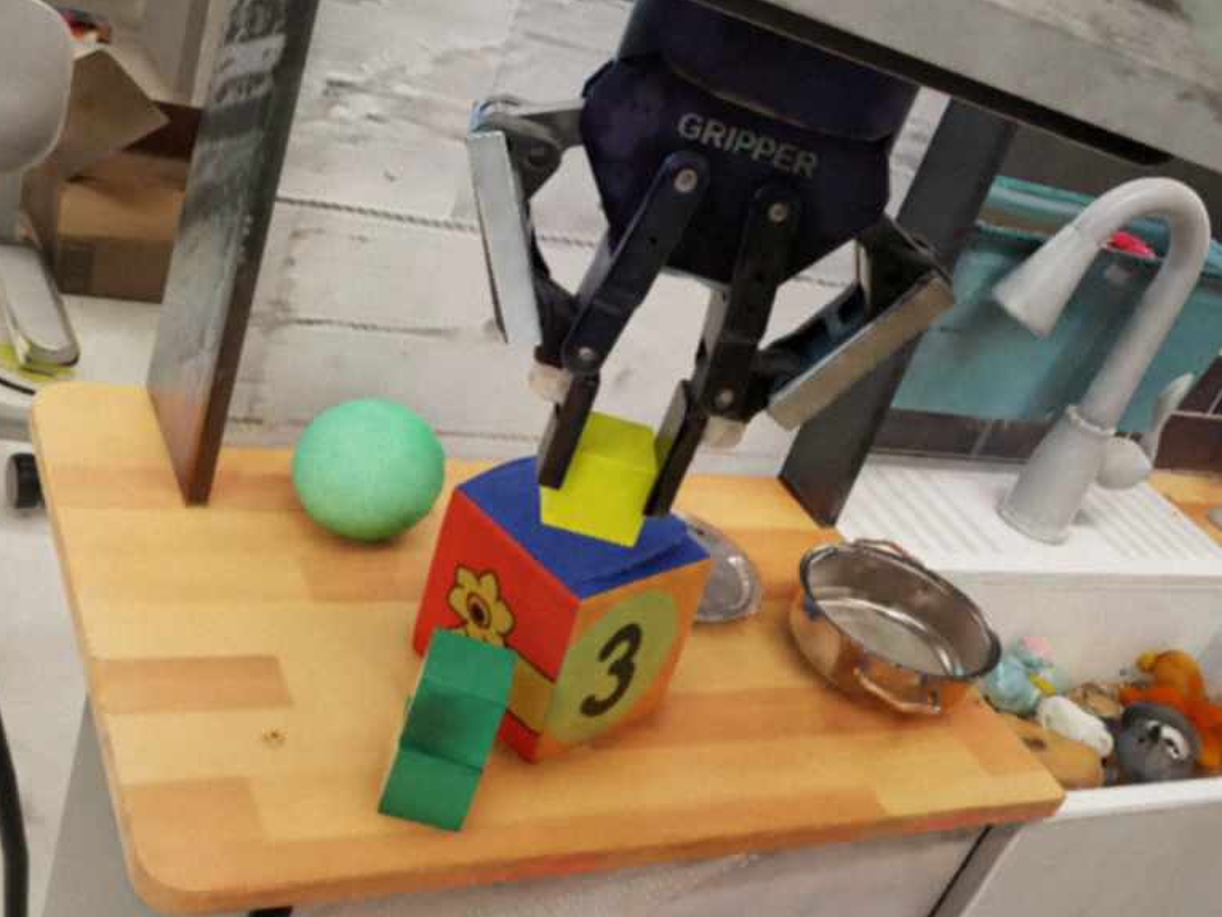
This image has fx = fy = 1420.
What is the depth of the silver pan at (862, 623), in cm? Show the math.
True size ≈ 9.4 cm
Edge pixels: (800, 564), (969, 689)
Size in pixels = √((969 − 800)² + (689 − 564)²) = 210 px
Depth = focal length × true size ÷ size in pixels = 1420 × 9.4 ÷ 210 = 63.6 cm
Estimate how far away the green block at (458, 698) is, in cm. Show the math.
True size ≈ 4.0 cm
Edge pixels: (441, 756), (477, 640)
Size in pixels = √((477 − 441)² + (756 − 640)²) = 121 px
Depth = focal length × true size ÷ size in pixels = 1420 × 4.0 ÷ 121 = 46.9 cm
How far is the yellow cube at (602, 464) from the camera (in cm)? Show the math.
True size ≈ 3.8 cm
Edge pixels: (584, 534), (616, 417)
Size in pixels = √((616 − 584)² + (534 − 417)²) = 121 px
Depth = focal length × true size ÷ size in pixels = 1420 × 3.8 ÷ 121 = 44.6 cm
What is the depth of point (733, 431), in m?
0.403
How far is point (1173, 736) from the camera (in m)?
0.786
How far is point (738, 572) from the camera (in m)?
0.691
